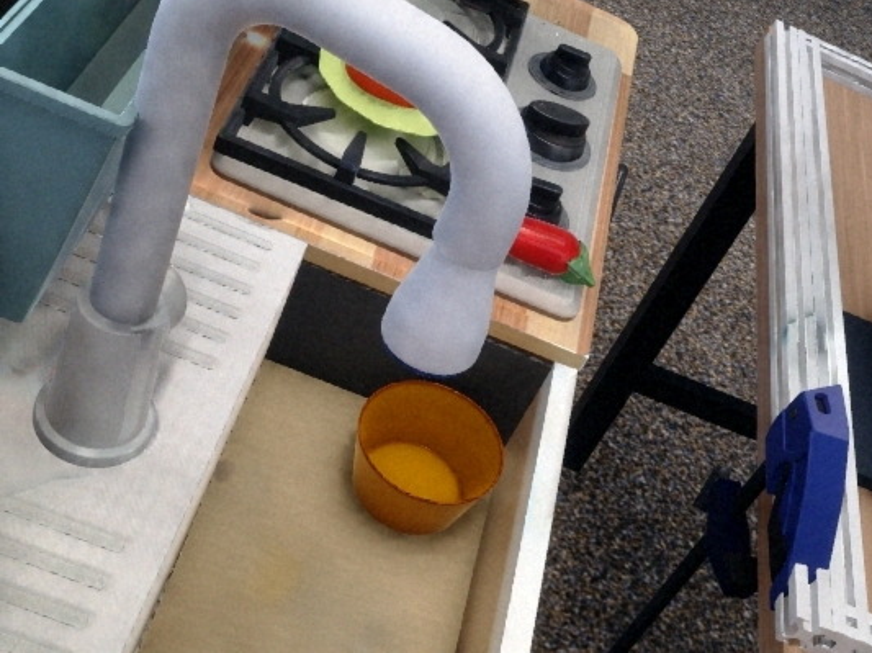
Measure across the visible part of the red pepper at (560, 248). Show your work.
Actual span: about 2.5 cm
Edges: (549, 273), (569, 231)
Span in pixels = sqrt((569 - 549)^2 + (273 - 231)^2) = 47 px
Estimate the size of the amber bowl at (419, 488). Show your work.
Actual span: about 8.3 cm
Edges: (364, 508), (471, 401)
Span in pixels = sqrt((471 - 364)^2 + (508 - 401)^2) = 151 px
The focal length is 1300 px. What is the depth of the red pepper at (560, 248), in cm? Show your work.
Depth = focal length * actual span / span in pixels = 1300 * 2.5 / 47 = 69.1 cm
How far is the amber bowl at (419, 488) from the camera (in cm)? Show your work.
Depth = focal length * actual span / span in pixels = 1300 * 8.3 / 151 = 71.5 cm
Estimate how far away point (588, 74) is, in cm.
86.5
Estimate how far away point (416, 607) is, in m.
0.660
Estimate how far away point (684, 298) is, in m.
1.226
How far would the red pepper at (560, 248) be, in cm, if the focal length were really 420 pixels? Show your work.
Depth = focal length * actual span / span in pixels = 420 * 2.5 / 47 = 22.3 cm
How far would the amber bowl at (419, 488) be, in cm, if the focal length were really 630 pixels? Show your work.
Depth = focal length * actual span / span in pixels = 630 * 8.3 / 151 = 34.6 cm
